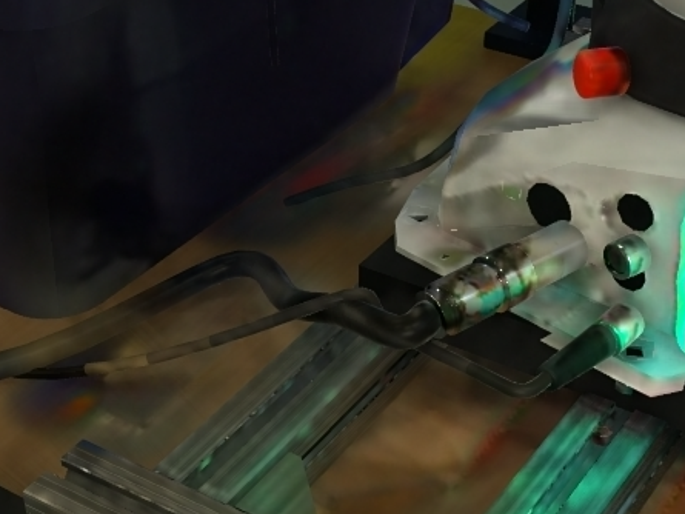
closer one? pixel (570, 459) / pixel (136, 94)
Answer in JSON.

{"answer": "pixel (570, 459)"}

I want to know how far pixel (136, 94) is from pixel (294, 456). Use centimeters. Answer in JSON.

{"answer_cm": 19.0}

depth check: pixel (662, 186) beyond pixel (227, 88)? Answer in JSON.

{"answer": false}

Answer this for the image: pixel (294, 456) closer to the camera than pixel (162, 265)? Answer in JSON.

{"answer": true}

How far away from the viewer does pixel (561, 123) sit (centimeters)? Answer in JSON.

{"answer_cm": 58.8}

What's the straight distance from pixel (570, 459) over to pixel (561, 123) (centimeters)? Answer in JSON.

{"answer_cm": 13.7}

